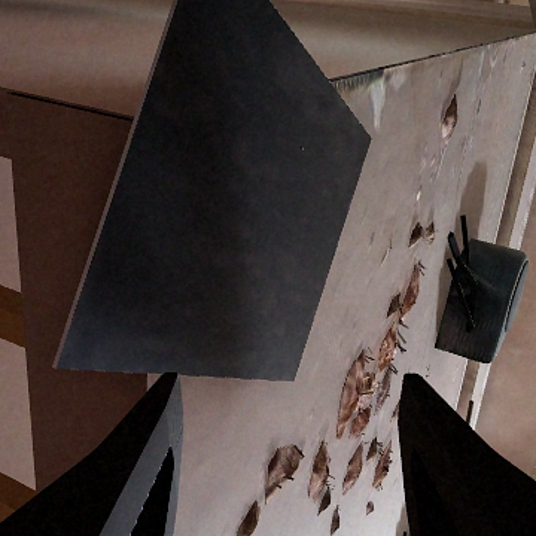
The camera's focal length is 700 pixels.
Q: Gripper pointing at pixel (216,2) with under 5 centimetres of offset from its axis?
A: No.
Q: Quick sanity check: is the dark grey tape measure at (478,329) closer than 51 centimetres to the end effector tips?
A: Yes.
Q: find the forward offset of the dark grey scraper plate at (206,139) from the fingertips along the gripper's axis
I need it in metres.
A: 0.043 metres.
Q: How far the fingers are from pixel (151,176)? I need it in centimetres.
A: 5.3 centimetres.
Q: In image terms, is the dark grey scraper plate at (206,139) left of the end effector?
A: Yes.
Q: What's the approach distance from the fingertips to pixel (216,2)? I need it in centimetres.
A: 5.0 centimetres.
